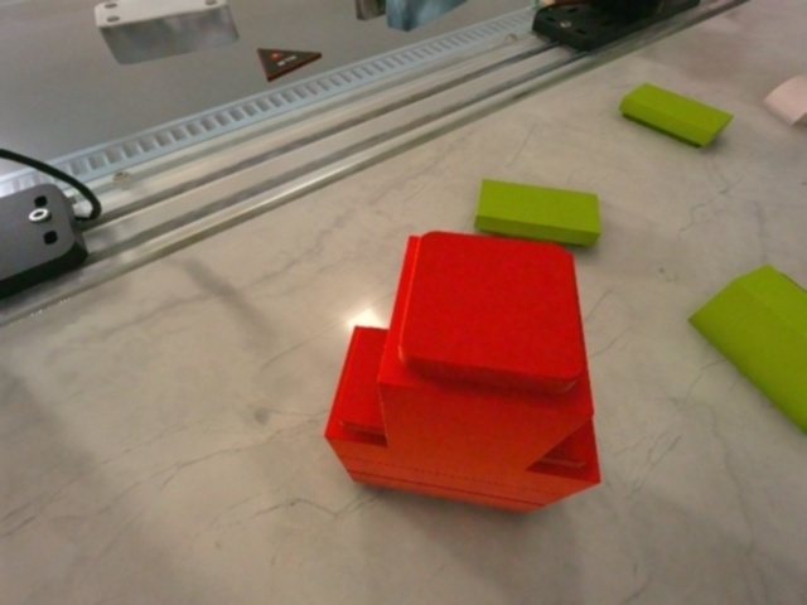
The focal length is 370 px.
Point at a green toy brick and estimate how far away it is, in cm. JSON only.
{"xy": [547, 211], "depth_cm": 19.8}
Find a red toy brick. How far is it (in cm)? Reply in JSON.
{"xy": [468, 348], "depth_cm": 5.3}
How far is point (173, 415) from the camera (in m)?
0.151
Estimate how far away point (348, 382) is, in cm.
9.1
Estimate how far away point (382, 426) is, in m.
0.085
